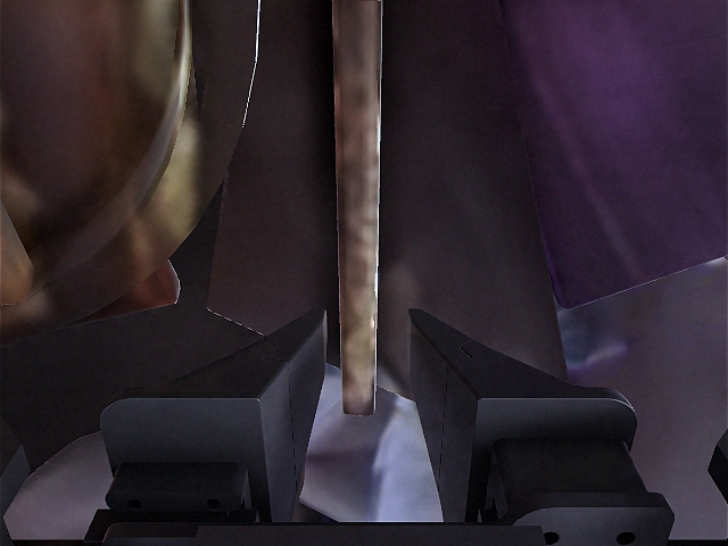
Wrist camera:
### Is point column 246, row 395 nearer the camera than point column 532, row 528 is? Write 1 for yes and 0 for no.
0

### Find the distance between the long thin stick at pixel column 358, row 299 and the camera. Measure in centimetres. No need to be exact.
24cm.

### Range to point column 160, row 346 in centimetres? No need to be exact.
45cm.

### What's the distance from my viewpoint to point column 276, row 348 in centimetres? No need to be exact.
14cm.

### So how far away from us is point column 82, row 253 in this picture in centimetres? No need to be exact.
16cm.

